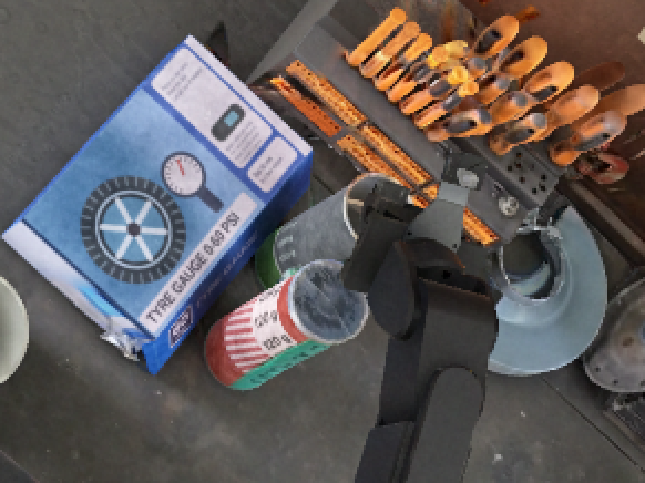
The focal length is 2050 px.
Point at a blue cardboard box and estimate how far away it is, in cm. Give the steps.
Position in the image: (140, 264)
Opposite edges: (77, 305), (263, 102)
Size in pixels = sqrt((263 - 77)**2 + (305 - 102)**2) = 275 px
True size ~ 24.8 cm
Distance from the camera = focal length * true size / size in pixels = 2050 * 24.8 / 275 = 184.9 cm
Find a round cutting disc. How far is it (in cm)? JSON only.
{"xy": [635, 311], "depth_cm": 198.0}
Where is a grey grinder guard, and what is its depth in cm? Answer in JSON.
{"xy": [575, 311], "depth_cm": 196.2}
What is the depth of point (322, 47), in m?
1.790
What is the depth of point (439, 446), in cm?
145.5
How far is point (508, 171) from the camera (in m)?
1.822
